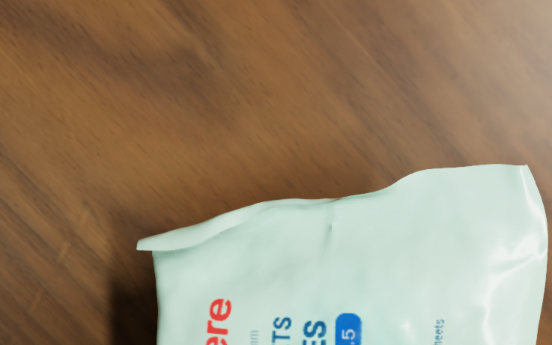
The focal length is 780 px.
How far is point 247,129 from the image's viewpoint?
0.699 feet

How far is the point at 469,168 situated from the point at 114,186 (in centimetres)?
11.0

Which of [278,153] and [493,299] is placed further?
[278,153]

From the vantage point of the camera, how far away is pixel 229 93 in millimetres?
212

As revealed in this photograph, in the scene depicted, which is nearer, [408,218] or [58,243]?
[408,218]

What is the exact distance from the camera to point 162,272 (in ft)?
0.539

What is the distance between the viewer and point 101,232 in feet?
0.729

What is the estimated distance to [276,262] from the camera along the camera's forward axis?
15.6 centimetres

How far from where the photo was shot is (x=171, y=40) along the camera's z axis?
0.211 m

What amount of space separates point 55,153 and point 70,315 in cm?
4.7

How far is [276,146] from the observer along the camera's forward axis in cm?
21.3

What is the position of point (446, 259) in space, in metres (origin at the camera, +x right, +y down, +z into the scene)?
(0.032, 0.016, 0.144)

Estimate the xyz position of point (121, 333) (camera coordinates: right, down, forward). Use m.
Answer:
(-0.045, 0.047, 0.227)

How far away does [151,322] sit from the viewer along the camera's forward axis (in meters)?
0.225

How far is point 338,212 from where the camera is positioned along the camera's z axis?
155 mm

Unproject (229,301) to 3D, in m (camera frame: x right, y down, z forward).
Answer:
(-0.009, 0.026, 0.155)

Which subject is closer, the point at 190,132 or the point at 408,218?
the point at 408,218

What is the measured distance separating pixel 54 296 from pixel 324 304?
109mm

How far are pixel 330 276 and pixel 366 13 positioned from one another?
84 millimetres

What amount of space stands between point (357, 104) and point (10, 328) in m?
0.120

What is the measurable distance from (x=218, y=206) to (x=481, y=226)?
0.298ft
